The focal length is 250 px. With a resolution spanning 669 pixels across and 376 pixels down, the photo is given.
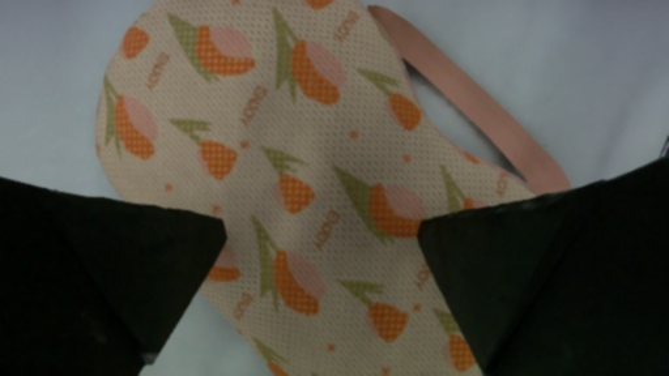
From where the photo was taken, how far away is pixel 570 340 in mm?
45

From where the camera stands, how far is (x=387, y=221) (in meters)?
0.12

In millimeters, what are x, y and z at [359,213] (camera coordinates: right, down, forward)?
(13, 13, 124)

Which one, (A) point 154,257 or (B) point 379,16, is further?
(B) point 379,16

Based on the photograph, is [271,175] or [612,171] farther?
[612,171]

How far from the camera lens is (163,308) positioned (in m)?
0.07

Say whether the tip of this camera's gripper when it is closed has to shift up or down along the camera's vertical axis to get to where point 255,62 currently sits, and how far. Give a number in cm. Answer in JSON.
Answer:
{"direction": "up", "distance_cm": 7.4}

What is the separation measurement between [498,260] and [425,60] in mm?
151

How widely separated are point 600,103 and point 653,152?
0.169ft

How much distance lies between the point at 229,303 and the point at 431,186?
0.13 meters

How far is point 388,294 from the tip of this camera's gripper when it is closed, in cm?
5.7

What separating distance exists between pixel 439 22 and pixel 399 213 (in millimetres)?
147

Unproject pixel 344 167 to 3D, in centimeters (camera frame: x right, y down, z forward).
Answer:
(0.5, -1.0, 12.5)

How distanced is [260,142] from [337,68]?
2.16 inches

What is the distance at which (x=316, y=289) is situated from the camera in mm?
126

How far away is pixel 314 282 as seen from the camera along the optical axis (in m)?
0.12

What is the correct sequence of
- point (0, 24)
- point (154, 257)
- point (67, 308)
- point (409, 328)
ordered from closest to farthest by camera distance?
point (67, 308) < point (154, 257) < point (409, 328) < point (0, 24)

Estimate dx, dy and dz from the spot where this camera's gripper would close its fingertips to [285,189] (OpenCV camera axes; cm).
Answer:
(-1.9, -0.9, 2.1)

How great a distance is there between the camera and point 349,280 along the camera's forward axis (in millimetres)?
124

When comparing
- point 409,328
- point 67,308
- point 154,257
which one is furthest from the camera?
point 409,328

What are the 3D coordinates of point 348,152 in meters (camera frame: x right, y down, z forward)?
(0.007, -0.018, 0.125)

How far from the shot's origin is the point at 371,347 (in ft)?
0.41

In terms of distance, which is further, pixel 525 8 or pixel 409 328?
pixel 525 8

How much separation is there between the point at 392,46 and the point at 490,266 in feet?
0.42

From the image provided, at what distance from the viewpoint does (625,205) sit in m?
0.04

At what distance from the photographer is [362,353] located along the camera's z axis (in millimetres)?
126

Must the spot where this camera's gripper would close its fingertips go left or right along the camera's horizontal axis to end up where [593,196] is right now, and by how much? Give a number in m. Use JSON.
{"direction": "right", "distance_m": 0.047}
